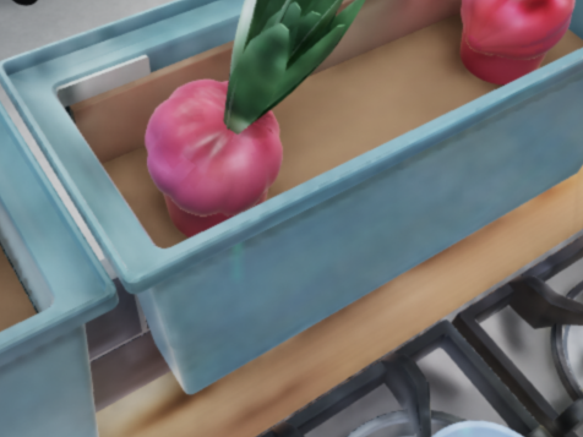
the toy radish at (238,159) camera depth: 231 millimeters
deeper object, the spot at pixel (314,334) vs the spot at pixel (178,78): the spot at pixel (314,334)
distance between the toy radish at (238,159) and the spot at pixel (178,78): 61 millimeters
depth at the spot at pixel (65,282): 204 millimeters
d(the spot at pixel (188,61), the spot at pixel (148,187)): 49 millimeters
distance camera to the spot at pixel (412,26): 337 millimeters
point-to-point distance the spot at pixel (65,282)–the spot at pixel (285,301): 99 millimeters
